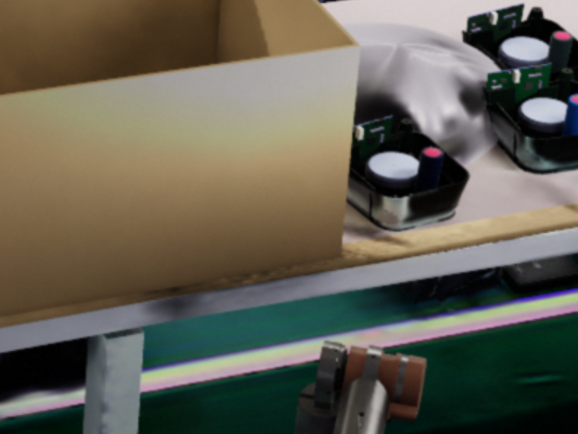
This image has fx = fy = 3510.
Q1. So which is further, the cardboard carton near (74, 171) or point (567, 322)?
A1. point (567, 322)

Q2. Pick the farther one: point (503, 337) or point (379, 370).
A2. point (503, 337)

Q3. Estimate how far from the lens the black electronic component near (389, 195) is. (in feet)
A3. 11.2 ft

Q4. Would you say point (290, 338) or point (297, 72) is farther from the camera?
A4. point (290, 338)

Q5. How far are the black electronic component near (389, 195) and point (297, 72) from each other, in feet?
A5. 0.8 ft

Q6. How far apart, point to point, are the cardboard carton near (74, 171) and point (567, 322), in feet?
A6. 3.6 ft

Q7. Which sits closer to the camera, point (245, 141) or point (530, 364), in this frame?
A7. point (245, 141)

